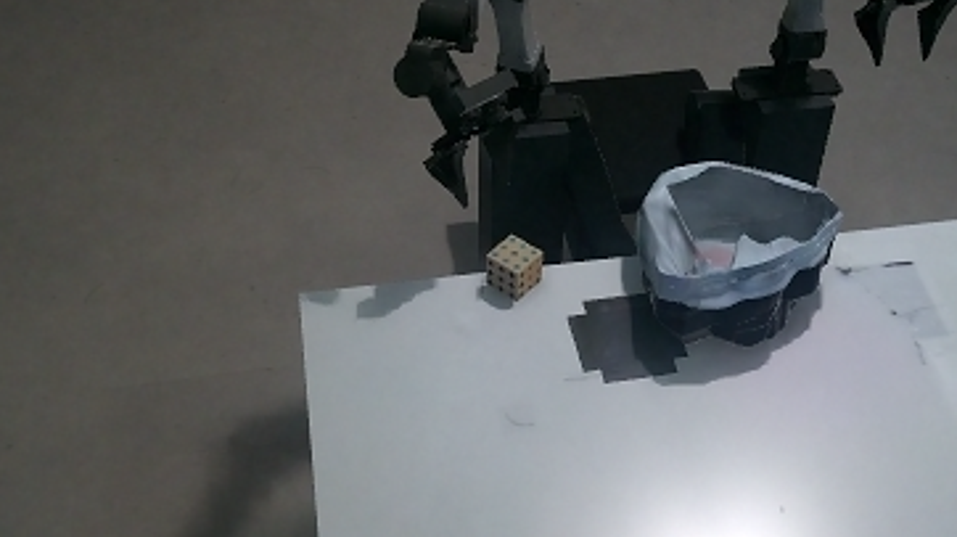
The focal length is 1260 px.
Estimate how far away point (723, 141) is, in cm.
237.2
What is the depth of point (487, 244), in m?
2.421
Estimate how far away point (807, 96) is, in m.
2.337
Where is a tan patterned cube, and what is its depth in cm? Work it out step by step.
Position in the image: (514, 273)
Edges: (489, 252), (539, 282)
Span in the image = √((539 - 489)² + (282 - 252)²) = 58 px
True span ≈ 8.7 cm
Depth = focal length · true span / span in the image = 1260 · 8.7 / 58 = 189.0 cm
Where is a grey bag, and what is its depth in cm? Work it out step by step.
Position in the image: (767, 255)
Edges: (637, 235), (819, 280)
Span in the image = √((819 - 637)² + (280 - 235)²) = 187 px
True span ≈ 25.9 cm
Depth = focal length · true span / span in the image = 1260 · 25.9 / 187 = 174.5 cm
